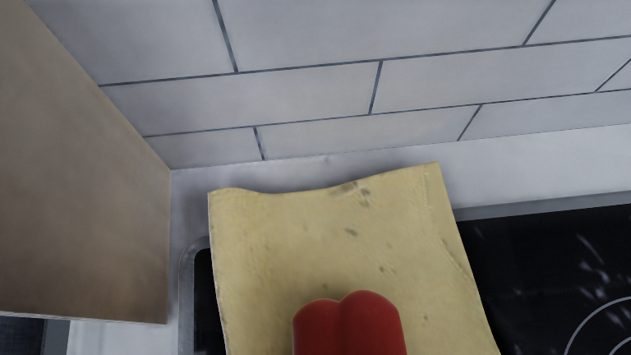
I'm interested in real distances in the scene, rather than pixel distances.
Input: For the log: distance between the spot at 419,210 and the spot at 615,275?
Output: 0.091 metres
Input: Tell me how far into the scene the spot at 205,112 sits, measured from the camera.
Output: 0.161 metres
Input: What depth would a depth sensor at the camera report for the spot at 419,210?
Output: 0.183 metres
